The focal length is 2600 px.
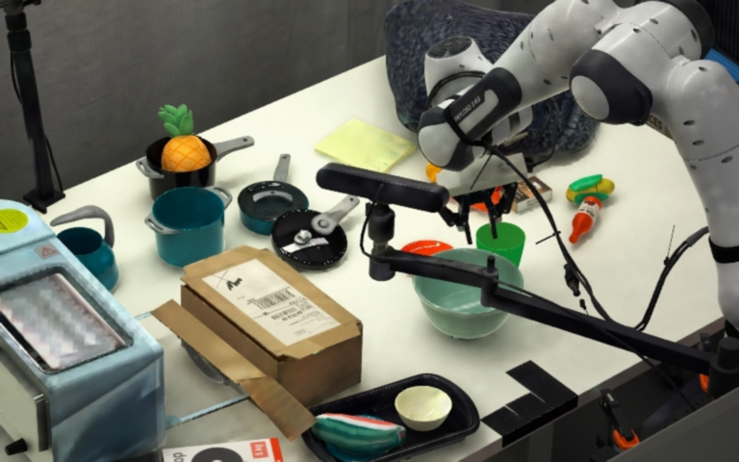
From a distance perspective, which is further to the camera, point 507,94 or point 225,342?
point 225,342

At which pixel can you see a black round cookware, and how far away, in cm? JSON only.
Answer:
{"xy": [293, 238], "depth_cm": 408.6}

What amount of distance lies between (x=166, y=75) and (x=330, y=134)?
1.295ft

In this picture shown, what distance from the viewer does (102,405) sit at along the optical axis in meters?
3.565

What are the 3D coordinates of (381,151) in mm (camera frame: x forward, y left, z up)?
(4342, -20, 132)

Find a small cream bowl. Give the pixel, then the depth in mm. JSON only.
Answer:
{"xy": [423, 409], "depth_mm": 3787}

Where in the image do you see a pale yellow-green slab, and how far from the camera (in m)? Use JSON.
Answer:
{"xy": [349, 150], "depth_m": 4.344}

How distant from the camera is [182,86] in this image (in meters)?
4.674

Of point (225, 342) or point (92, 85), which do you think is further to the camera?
point (92, 85)

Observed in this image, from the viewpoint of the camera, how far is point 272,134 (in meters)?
4.396

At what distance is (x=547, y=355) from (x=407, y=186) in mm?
645

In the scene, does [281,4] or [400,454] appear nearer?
[400,454]

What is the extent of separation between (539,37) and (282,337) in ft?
1.939

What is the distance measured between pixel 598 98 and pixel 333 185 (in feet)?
1.185

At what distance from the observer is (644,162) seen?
4349 mm

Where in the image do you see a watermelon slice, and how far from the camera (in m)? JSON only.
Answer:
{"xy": [359, 440], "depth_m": 3.667}

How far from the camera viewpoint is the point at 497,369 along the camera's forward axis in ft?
12.737

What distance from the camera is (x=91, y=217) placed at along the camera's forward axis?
3.974 meters

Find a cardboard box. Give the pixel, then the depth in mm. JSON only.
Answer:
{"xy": [243, 307], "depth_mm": 3791}

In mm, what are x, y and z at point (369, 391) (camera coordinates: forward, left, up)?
(3786, -1, -233)

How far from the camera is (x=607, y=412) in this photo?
375.8cm

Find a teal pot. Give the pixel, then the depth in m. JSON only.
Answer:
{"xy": [191, 238], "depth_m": 4.031}

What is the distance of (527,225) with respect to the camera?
13.748 ft
